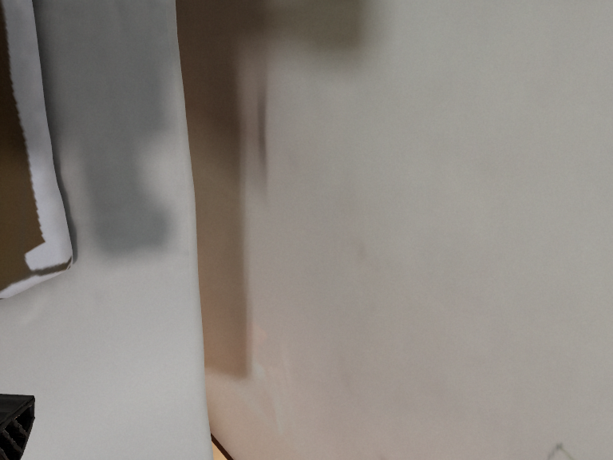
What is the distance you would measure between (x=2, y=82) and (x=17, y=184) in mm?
44

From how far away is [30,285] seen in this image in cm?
32.1

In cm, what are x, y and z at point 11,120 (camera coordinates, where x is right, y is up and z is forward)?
(-12.2, 4.5, 28.9)

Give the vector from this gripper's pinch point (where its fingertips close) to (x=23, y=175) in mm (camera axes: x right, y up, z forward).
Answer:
(-46, 9, 110)

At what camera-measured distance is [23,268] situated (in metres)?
0.316

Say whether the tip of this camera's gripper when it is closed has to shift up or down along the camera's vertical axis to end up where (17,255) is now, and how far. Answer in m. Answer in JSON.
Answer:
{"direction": "down", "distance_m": 0.026}

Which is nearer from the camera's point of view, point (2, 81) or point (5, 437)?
point (5, 437)

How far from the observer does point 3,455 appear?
0.154 m

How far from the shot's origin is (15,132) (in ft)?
0.956

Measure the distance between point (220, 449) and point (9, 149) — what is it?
81.9cm

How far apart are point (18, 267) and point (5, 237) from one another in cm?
1.6

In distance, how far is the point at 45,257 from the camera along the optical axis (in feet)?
1.049

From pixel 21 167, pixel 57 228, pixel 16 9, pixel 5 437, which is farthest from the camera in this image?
pixel 57 228

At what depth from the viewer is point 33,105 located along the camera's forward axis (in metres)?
0.292

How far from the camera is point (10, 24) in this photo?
0.275m

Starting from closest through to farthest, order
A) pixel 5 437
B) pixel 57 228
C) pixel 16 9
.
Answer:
pixel 5 437, pixel 16 9, pixel 57 228

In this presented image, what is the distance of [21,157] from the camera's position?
0.297 meters

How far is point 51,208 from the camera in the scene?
0.313 meters

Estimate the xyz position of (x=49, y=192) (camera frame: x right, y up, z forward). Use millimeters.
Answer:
(-115, 17, 312)

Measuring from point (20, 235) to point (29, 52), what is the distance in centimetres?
8.0

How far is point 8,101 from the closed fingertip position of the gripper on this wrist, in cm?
11.3

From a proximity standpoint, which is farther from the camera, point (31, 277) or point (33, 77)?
point (31, 277)

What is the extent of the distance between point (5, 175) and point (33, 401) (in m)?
0.156

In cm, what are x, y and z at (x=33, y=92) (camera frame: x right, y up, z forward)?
(-11.3, 5.7, 29.0)

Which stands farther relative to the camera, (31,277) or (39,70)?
(31,277)

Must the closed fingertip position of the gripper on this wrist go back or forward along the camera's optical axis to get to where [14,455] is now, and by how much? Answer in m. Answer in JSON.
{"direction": "back", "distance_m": 0.028}
